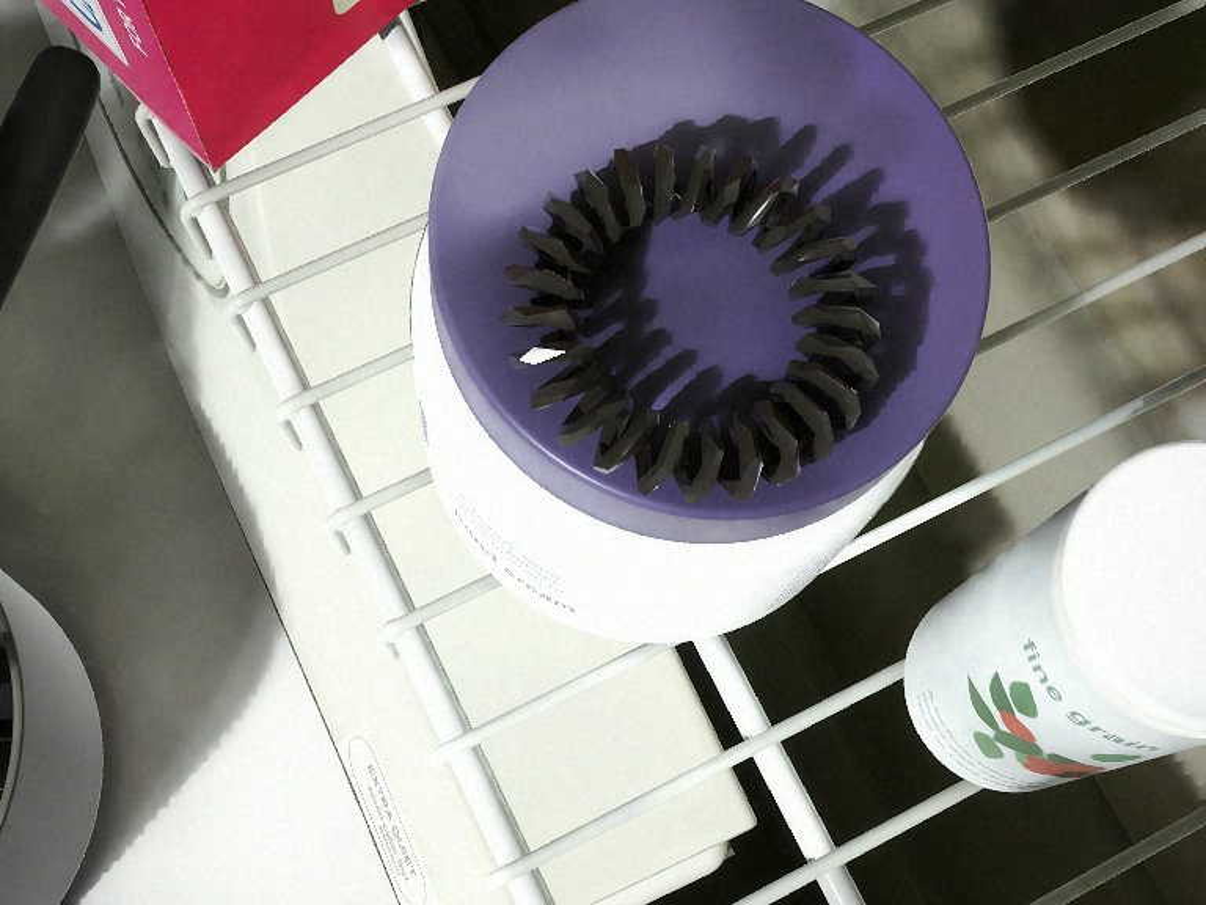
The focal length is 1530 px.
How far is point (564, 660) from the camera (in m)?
0.533
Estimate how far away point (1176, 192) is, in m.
0.560
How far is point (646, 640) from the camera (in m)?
0.287
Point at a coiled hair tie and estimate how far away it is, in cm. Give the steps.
Position in the image: (611, 222)
Opposite edges: (518, 232), (860, 409)
Size in the image = sqrt((860 - 518)^2 + (409 - 232)^2) = 385 px
True size: about 5.3 cm
Distance = focal length * true size / size in the image = 1530 * 5.3 / 385 = 21.1 cm
